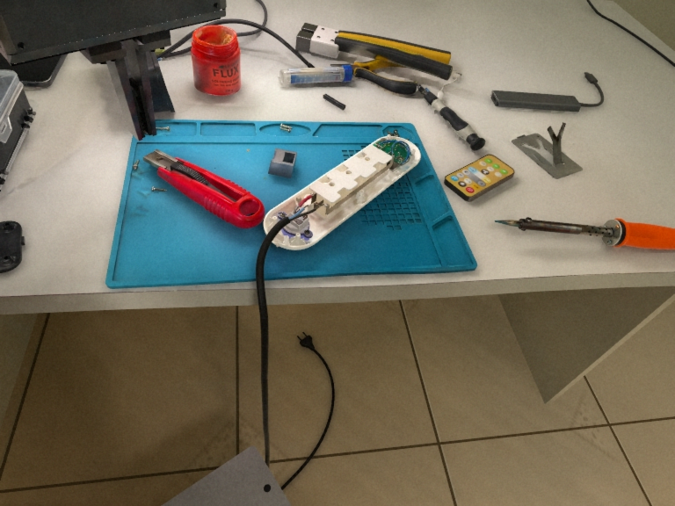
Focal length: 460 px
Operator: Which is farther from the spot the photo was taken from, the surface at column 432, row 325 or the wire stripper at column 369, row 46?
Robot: The surface at column 432, row 325
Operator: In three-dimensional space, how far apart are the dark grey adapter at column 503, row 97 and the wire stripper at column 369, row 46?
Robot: 19.7 cm
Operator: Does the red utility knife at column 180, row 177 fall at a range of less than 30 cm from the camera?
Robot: No
